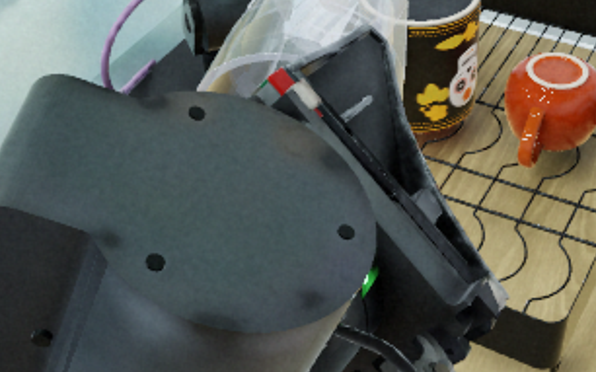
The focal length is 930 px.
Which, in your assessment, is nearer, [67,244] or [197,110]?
[67,244]

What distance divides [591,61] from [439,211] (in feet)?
2.212

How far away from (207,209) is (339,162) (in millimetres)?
32

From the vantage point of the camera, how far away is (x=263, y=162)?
0.175m

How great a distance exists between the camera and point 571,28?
2.989 feet

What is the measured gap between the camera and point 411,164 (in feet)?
1.028

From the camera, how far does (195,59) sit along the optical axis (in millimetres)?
912

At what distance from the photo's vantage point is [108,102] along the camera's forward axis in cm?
17.2

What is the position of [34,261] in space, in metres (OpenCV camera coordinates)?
(-0.044, 0.013, 0.157)

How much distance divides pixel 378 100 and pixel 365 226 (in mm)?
166

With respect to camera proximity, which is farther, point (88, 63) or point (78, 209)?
point (88, 63)

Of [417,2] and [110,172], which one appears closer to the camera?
[110,172]

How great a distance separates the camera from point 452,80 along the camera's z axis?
0.770 m

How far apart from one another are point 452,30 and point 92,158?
609 millimetres

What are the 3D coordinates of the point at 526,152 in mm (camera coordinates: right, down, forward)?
(185, -27, 742)

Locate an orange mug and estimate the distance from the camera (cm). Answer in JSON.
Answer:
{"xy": [538, 113], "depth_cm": 74.4}

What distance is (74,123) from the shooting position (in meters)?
0.165

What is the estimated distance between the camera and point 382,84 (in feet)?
1.110
